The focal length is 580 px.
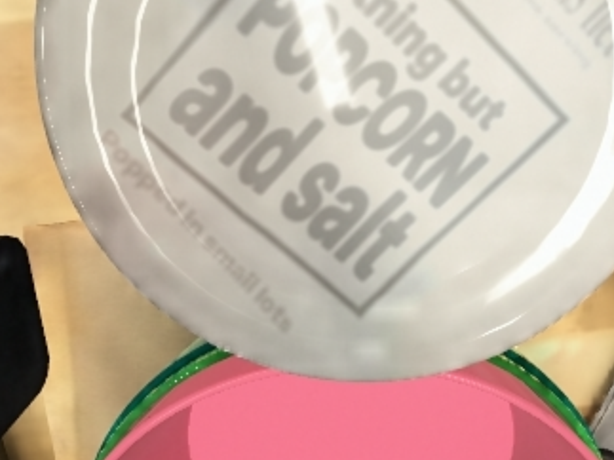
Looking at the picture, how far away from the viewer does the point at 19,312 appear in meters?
0.076

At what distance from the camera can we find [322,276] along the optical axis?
0.253ft

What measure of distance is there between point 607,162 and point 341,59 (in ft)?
0.114

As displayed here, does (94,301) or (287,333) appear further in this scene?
(94,301)

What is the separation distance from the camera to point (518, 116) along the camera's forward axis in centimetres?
6.8

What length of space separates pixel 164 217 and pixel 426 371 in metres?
0.040

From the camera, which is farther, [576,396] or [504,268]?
[576,396]

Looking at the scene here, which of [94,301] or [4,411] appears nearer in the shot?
[4,411]

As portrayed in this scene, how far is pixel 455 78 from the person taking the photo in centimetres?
6.7

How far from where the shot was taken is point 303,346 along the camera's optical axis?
3.13 inches

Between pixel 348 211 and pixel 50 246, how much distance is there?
0.415ft

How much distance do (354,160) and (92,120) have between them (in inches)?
1.23

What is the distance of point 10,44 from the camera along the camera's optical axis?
0.154 meters

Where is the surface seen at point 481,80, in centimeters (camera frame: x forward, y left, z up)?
(6.6, -2.1, 1.8)

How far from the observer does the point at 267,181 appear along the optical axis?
0.073m

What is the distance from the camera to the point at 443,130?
0.226 ft

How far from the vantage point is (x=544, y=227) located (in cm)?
7.2

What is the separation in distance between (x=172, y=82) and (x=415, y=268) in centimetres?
3.8

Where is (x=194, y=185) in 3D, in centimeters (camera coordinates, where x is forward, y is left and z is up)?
(7.4, 1.4, 0.6)

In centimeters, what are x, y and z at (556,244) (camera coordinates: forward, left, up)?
(7.2, -3.2, -0.2)

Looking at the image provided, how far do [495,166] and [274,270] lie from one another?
3.1 centimetres
